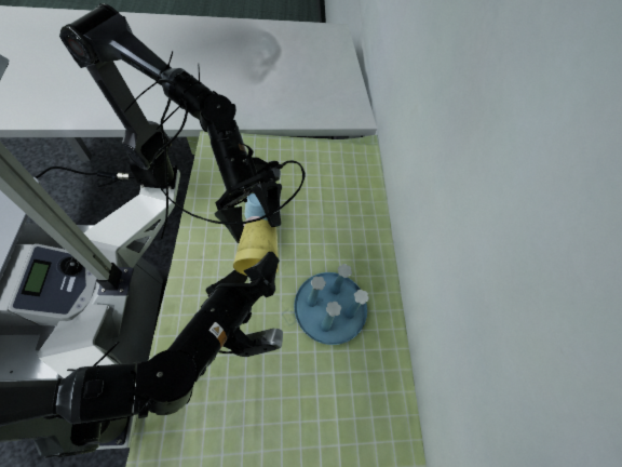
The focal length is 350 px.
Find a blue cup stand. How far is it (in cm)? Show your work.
Position in the image: (343, 317)
Endpoints: (311, 276), (352, 338)
Apparent size = sqrt((352 - 311)^2 + (338 - 276)^2) = 74 px
True size ≈ 18.3 cm
Depth = focal length * true size / apparent size = 350 * 18.3 / 74 = 86.6 cm
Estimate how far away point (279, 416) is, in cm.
75.5
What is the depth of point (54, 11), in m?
1.283
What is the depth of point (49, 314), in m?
0.788
